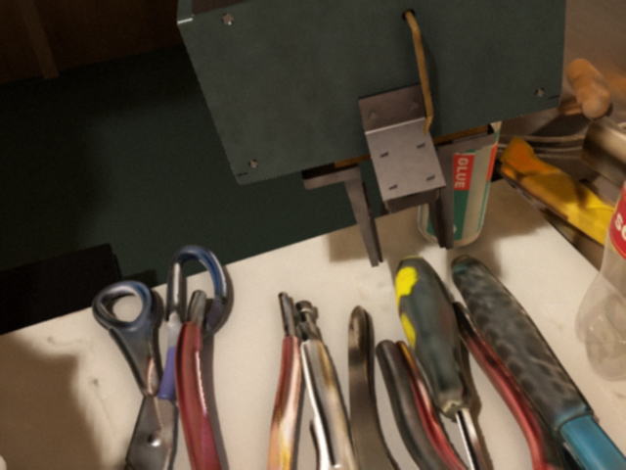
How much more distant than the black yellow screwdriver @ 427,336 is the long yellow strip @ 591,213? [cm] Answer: Approximately 5.6 centimeters
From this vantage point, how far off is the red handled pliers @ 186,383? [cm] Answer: Approximately 35.3 centimeters
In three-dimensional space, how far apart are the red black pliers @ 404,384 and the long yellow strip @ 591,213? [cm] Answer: Approximately 16.5 centimeters
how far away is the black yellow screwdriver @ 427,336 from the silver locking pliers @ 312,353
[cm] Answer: Approximately 6.4 centimeters
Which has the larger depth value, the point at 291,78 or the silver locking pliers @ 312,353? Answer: The silver locking pliers @ 312,353
